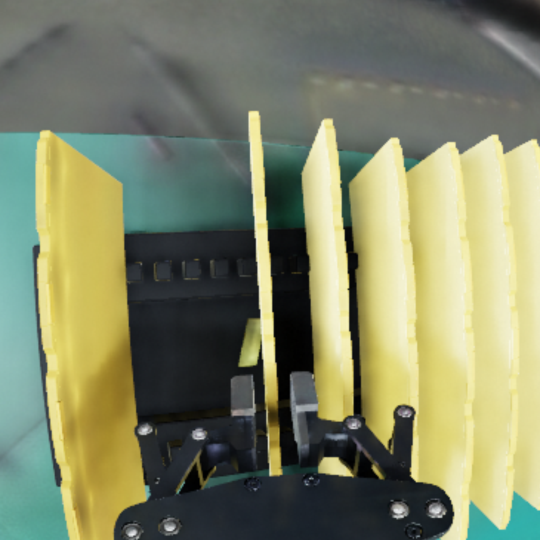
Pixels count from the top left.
<question>What depth does the camera see the yellow board at pixel (256, 182) at? Reply in plain English.</question>
<answer>0.187 m.</answer>
<question>Could you estimate how far point (231, 227) is from the camera? Reply in plain English.</question>
<answer>Around 0.315 m.</answer>
<question>When you look at this photo, can you tell me which of the two, point (366, 304) or point (338, 454), is positioned farther away from the camera that took it? Reply in plain English.</question>
<answer>Point (366, 304) is more distant.</answer>
